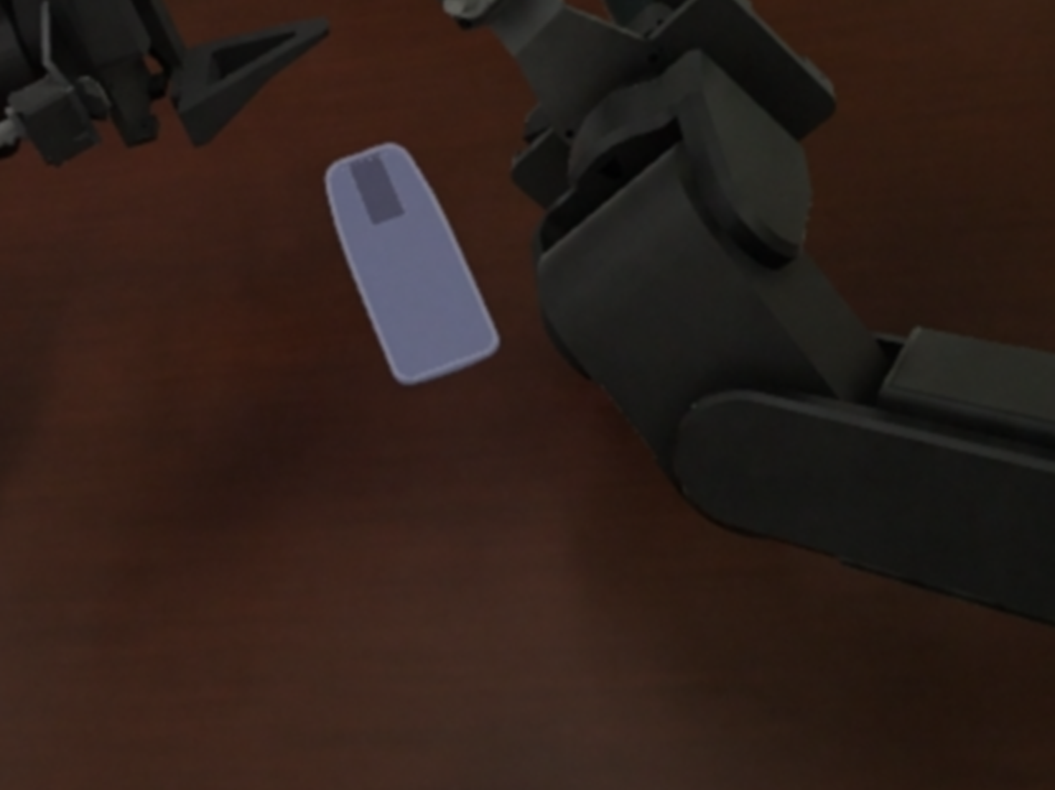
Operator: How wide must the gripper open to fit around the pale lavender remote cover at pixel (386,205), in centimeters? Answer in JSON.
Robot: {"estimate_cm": 5.5}
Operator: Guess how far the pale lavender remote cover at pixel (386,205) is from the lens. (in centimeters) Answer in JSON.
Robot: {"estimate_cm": 63.6}
